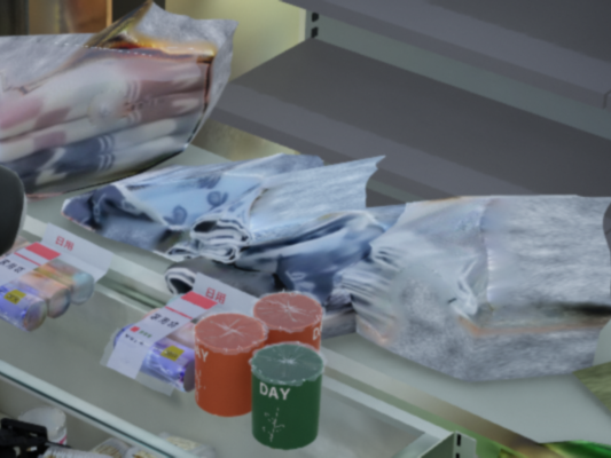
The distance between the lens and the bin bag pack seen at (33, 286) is 2.95 m.
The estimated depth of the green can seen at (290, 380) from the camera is 2.69 m.
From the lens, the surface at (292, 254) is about 2.94 m away.
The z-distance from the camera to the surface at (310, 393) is 2.70 m.
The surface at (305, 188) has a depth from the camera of 3.01 m.
